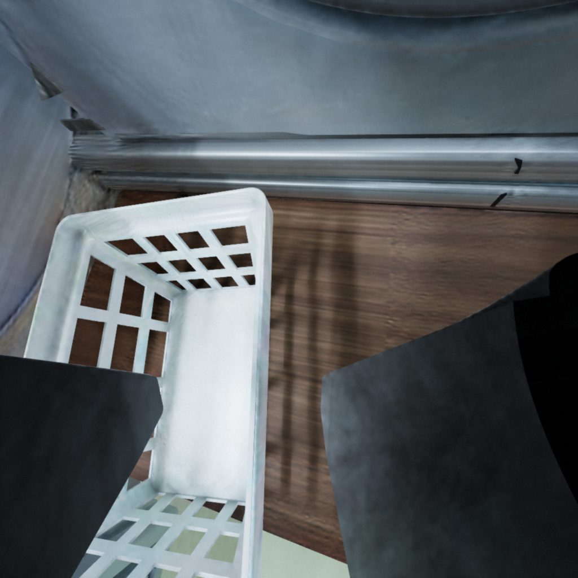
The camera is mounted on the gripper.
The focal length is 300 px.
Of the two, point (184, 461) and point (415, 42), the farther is point (184, 461).
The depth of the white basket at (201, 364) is 17 cm.
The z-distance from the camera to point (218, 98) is 13 cm.
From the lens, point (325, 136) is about 14 cm away.
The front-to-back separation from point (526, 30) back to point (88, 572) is 2 cm.
